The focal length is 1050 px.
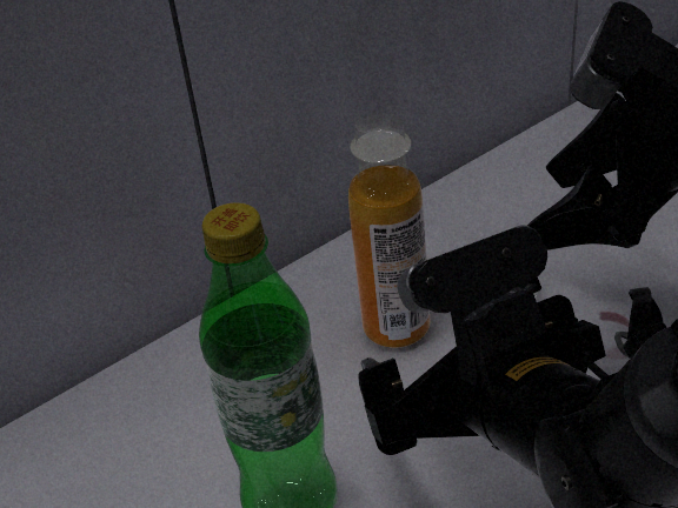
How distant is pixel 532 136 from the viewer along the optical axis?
39.10 inches

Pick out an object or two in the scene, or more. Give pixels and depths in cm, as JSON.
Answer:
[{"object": "green soda bottle", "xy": [279, 362], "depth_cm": 56.1}, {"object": "orange juice bottle", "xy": [394, 198], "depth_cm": 70.5}]

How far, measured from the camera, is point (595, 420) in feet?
1.383

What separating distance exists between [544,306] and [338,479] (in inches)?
7.53

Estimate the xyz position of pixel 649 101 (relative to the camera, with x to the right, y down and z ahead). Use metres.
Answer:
(0.183, -0.090, 0.613)

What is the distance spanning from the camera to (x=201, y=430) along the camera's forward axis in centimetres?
75.3

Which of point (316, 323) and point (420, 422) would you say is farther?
point (316, 323)

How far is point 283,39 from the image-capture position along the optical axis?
2.536ft

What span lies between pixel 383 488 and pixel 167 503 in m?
0.145

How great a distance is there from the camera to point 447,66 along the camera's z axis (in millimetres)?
897

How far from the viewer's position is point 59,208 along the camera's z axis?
0.723 metres

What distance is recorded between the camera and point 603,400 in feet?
1.365

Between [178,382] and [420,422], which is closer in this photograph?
[420,422]

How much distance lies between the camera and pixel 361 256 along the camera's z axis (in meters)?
0.744

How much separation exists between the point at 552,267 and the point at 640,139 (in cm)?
22.9

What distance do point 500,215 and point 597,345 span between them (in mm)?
307

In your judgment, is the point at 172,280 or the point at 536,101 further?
the point at 536,101

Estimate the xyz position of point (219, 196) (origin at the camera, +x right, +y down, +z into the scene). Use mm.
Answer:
(-91, -44, 808)
